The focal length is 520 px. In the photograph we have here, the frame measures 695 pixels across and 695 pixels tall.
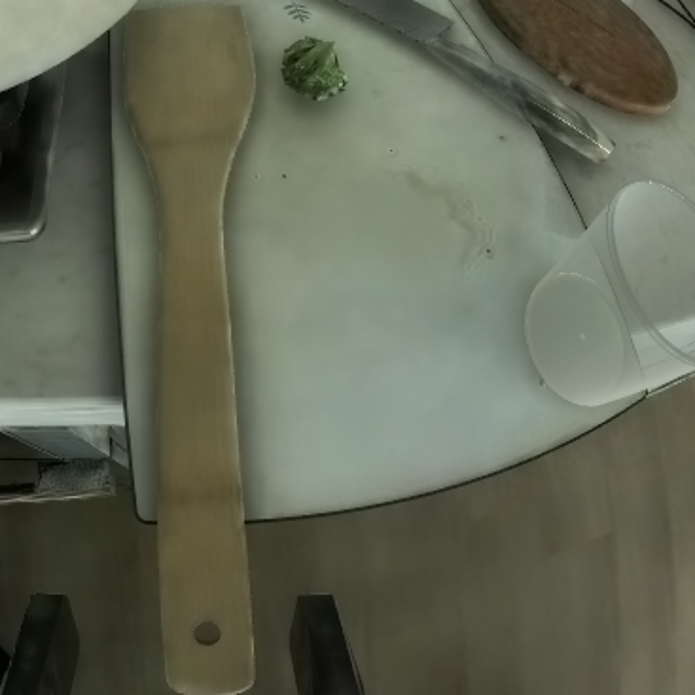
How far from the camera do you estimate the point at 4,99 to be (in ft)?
0.48

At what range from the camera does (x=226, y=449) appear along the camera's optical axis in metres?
0.16

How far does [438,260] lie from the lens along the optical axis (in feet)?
0.69

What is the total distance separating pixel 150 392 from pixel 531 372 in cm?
14.3

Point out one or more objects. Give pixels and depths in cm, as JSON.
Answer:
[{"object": "wooden spatula", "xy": [186, 105], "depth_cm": 19.9}, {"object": "round trivet", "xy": [591, 48], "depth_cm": 30.2}, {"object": "translucent cup", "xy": [625, 336], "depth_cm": 15.2}]

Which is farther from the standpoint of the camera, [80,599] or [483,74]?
[80,599]

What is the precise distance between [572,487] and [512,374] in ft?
4.02

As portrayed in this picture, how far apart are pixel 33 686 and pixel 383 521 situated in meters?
1.11

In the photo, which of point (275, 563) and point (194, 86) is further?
point (275, 563)

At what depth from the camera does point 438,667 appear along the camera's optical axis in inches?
40.92

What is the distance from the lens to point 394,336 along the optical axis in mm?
194

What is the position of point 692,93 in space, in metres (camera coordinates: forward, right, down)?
(0.340, 0.302, -0.181)

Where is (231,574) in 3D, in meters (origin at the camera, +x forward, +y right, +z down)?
(0.147, -0.030, 0.069)

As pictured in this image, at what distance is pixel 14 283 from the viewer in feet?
0.56

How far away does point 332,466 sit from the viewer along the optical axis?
0.17 meters

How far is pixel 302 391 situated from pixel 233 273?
50 mm

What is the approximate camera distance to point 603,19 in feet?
1.07

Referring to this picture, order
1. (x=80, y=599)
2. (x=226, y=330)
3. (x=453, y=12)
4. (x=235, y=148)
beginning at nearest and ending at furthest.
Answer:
1. (x=226, y=330)
2. (x=235, y=148)
3. (x=453, y=12)
4. (x=80, y=599)
